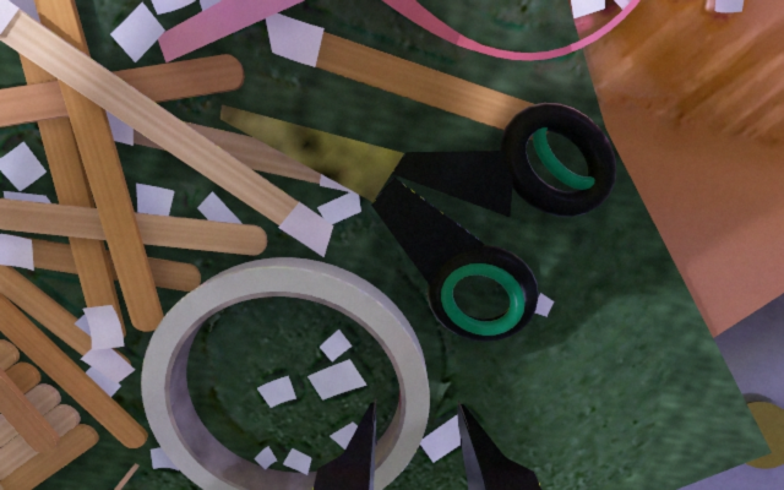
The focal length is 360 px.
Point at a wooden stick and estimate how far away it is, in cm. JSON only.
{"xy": [355, 65], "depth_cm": 10.6}
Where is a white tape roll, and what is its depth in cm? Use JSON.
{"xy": [409, 420], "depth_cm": 12.4}
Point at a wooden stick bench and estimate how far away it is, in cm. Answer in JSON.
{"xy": [37, 458], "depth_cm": 13.5}
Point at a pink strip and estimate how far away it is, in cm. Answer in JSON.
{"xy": [175, 39], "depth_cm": 10.3}
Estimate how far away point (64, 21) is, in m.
0.10
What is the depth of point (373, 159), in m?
0.11
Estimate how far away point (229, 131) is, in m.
0.11
